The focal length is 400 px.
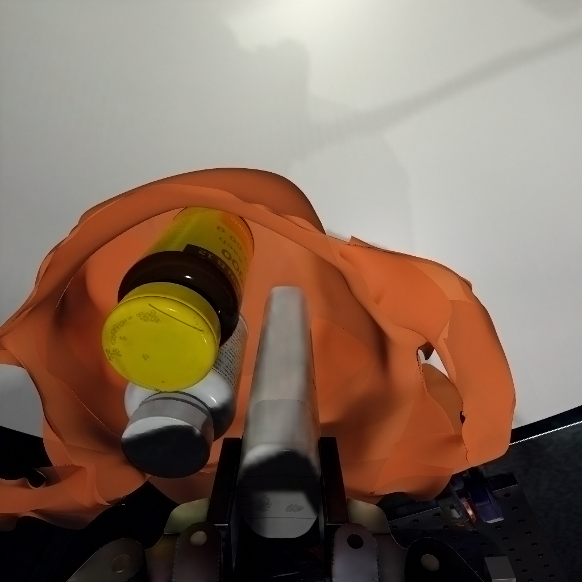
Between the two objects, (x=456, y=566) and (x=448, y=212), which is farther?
(x=448, y=212)

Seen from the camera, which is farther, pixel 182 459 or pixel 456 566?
pixel 182 459

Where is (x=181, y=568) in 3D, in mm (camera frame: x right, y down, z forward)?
(-27, 68, 97)

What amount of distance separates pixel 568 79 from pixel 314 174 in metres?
0.132

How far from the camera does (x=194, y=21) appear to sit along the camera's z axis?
0.184m

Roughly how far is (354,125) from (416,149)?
36 mm

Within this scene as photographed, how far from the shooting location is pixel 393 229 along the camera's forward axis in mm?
231

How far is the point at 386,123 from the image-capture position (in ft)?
0.670

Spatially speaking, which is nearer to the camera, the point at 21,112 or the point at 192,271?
the point at 192,271

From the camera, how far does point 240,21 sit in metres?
0.184

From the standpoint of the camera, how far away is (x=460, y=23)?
0.184 meters

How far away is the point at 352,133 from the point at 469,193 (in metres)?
0.075

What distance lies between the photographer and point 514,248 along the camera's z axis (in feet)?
0.776

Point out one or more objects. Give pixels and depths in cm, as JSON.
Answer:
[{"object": "slim white container", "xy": [282, 357], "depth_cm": 16.4}]

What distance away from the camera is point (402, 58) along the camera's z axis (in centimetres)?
19.1

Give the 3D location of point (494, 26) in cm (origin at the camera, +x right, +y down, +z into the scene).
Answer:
(9.5, -12.3, 18.5)

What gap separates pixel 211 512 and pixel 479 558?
0.506m

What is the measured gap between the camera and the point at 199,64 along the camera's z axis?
0.192 metres
